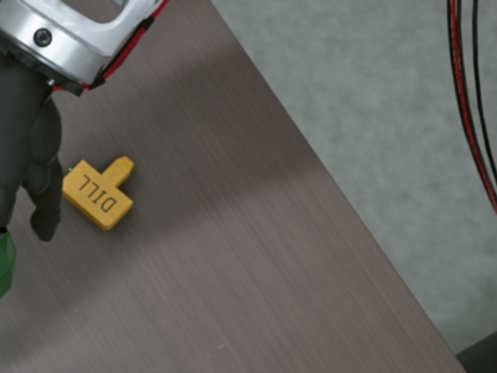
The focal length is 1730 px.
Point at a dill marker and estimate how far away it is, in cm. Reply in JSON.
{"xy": [95, 194], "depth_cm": 133.1}
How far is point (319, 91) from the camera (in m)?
2.239
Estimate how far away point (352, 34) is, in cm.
227.6
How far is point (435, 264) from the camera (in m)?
2.171
